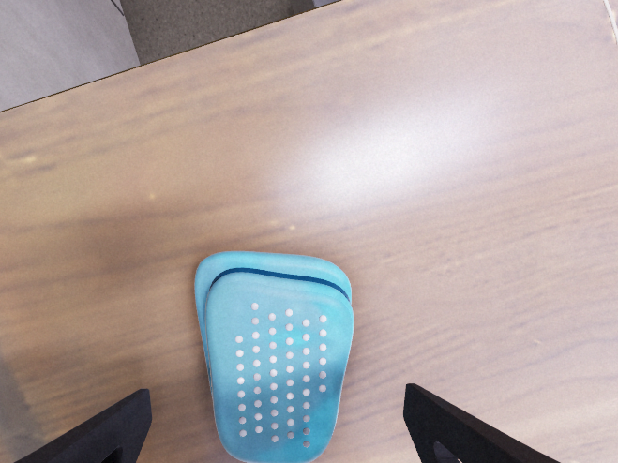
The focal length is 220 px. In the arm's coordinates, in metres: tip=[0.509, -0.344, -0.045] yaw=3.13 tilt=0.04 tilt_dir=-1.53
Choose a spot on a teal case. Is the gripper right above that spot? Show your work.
Teal case: at (269, 414)
Going straight down, the gripper lands at: (276, 387)
Gap right in the image ~ -0.003 m
Gap up in the image ~ -0.012 m
Image right, in the arm's axes = (cos(yaw), sin(yaw)) = (cos(3.13), sin(3.13)) = (-1.000, 0.012)
Image up, in the arm's axes = (-sin(yaw), cos(yaw)) = (-0.012, -1.000)
Move = gap right * image right + gap up * image up = -0.003 * (-1.000, 0.012) + (-0.012) * (-0.012, -1.000) = (0.003, 0.012) m
Goal = tip + move = (0.509, -0.344) + (0.003, 0.012) = (0.512, -0.332) m
Length of the move = sqrt(0.003**2 + 0.012**2) = 0.012 m
Lined up (within 0.02 m)? 0.012 < 0.02, so yes
